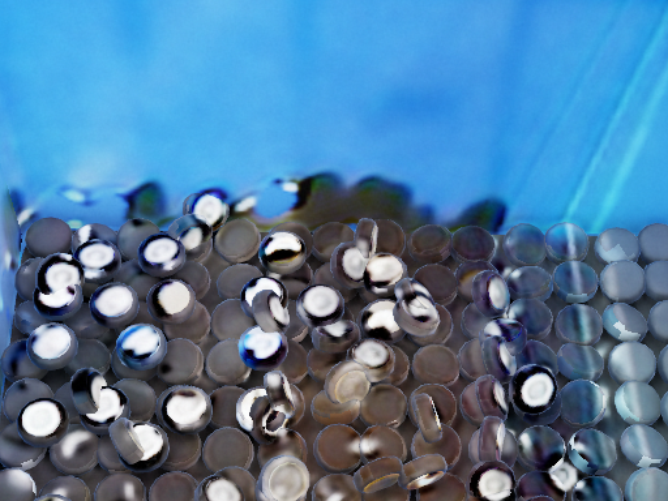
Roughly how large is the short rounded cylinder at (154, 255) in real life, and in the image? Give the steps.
Actual size ~ 3.3 cm
Edges: (137, 255), (184, 255)
Apparent size = 184 - 137 = 47 px
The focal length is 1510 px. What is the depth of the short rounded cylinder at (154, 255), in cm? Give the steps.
Distance from the camera = focal length * actual size / apparent size = 1510 * 3.3 / 47 = 106.0 cm
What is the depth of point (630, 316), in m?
1.079
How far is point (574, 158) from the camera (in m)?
1.063
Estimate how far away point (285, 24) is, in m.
0.944
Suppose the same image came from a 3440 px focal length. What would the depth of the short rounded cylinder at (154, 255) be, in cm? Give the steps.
Distance from the camera = focal length * actual size / apparent size = 3440 * 3.3 / 47 = 241.5 cm
